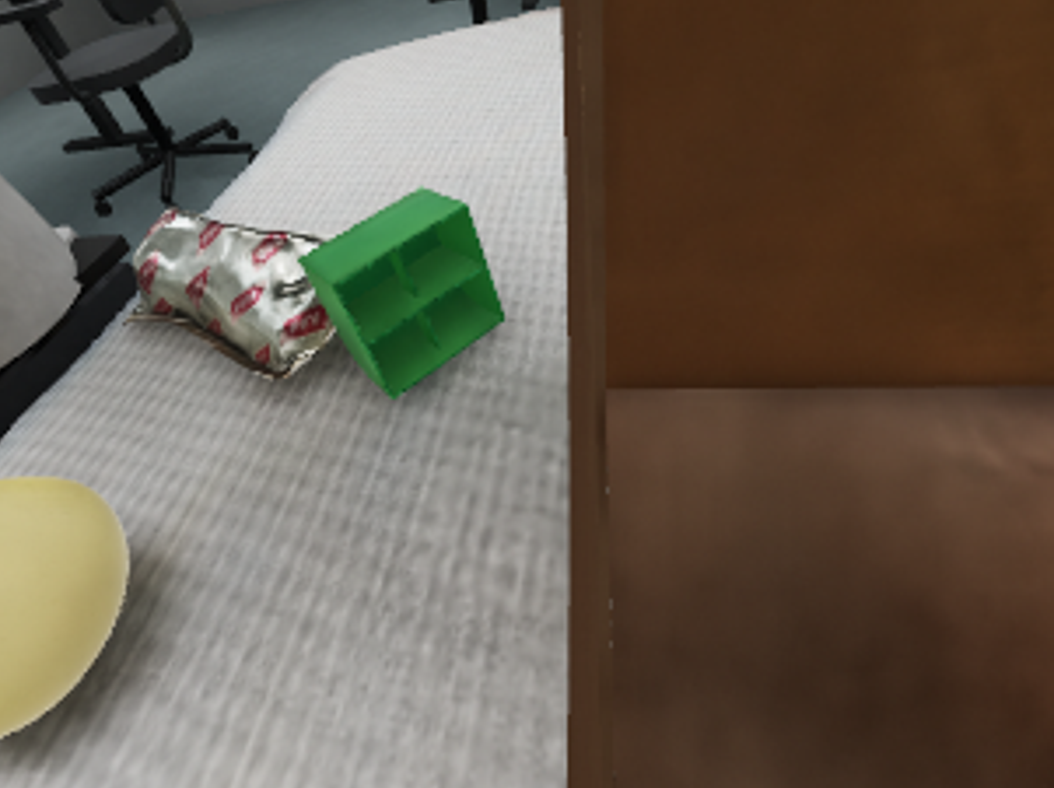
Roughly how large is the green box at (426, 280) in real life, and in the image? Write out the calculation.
Real size: about 7.0 cm
Edges: (338, 332), (482, 248)
Apparent size = sqrt((482 - 338)^2 + (332 - 248)^2) = 167 px
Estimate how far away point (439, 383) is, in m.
0.255
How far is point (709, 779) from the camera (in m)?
0.142
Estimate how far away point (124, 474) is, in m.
0.256
